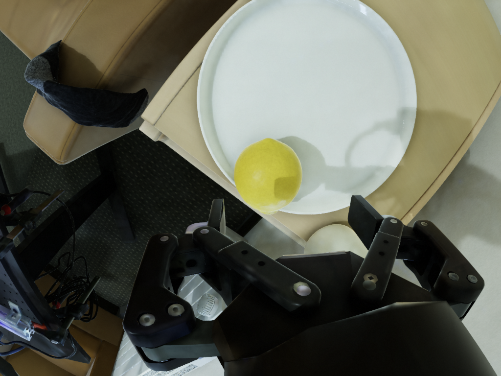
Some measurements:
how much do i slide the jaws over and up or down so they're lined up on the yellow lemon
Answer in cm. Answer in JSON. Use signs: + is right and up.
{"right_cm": -1.2, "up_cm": 1.2}
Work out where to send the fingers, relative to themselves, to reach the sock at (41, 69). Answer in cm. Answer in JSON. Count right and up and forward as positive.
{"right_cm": -26.5, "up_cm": 12.9, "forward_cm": 7.8}
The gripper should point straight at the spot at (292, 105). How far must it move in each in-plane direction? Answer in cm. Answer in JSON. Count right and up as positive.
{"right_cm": 2.3, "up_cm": 6.1}
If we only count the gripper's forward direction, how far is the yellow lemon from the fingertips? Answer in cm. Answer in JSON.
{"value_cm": 4.9}
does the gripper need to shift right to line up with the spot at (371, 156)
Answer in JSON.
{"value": true}
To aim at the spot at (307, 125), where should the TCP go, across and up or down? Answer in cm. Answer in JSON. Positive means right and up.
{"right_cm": 4.2, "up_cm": 3.9}
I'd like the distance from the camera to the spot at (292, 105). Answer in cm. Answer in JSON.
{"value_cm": 25.5}
